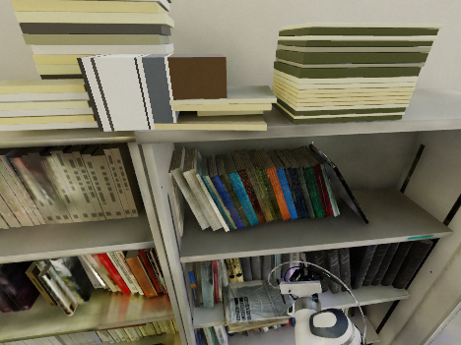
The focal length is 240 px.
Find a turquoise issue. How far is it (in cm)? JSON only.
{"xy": [230, 173], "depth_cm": 72.6}
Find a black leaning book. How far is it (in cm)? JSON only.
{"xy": [334, 169], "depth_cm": 70.8}
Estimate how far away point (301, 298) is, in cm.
81.0
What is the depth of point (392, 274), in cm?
104.4
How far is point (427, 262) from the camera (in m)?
0.964
